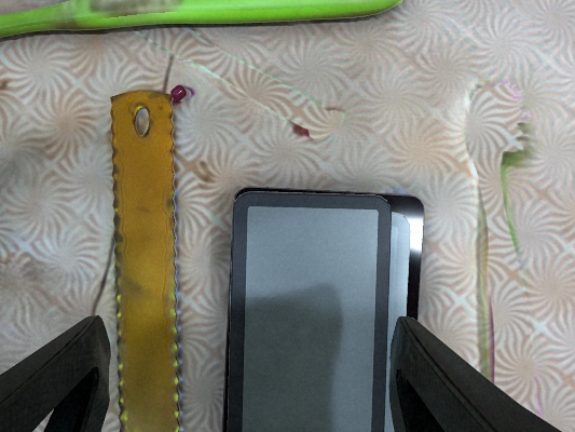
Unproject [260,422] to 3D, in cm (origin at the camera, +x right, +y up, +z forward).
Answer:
(-0.9, -6.9, 12.9)

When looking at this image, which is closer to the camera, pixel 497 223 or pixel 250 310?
pixel 250 310

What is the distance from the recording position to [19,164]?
0.146 metres

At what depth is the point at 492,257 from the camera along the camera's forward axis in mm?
159

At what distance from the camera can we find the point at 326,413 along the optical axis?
13.1 cm

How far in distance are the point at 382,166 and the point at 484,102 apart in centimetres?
4.8

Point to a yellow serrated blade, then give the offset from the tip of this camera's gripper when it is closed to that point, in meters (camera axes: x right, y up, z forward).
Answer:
[153,193], offset (-0.042, 0.039, 0.051)

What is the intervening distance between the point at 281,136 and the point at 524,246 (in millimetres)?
107

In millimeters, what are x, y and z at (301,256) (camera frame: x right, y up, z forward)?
(5, -13, 129)

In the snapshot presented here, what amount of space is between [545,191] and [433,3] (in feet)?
0.285

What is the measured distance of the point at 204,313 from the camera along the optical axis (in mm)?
152

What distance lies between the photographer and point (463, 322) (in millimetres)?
159

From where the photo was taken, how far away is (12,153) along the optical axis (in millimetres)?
146

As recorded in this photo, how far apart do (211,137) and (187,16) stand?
44 millimetres

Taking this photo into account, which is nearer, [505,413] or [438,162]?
[505,413]

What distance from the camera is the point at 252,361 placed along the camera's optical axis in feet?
0.420

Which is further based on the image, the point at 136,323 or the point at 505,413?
the point at 136,323

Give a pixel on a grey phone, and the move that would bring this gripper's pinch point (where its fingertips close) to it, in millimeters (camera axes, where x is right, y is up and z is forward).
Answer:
(312,363), offset (19, -18, 32)

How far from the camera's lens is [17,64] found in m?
0.146
